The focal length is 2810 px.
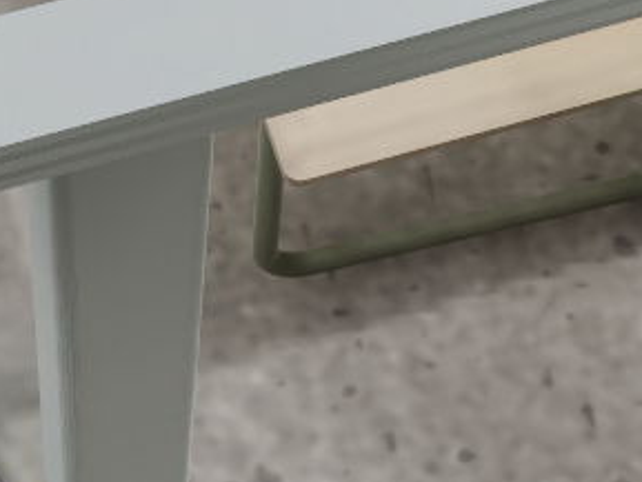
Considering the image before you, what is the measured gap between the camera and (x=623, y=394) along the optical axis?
267.7cm

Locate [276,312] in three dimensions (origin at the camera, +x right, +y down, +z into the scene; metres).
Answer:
(-0.042, 0.068, 2.688)

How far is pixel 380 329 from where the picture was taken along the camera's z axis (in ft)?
8.817

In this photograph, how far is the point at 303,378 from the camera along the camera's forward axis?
2661 mm

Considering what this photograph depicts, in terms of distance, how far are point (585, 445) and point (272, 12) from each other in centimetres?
184.0

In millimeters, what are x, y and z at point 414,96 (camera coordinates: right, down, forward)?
(76, -117, 2280)

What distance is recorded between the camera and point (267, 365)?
2665 mm

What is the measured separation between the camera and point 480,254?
272.7 centimetres

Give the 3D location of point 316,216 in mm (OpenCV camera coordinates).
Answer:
(-4, -24, 2732)

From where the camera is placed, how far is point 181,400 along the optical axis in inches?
42.46

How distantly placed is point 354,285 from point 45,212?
1803mm

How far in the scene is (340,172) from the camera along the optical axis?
225.2 cm

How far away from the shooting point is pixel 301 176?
224.3 cm

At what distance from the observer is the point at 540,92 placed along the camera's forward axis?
2.289 metres
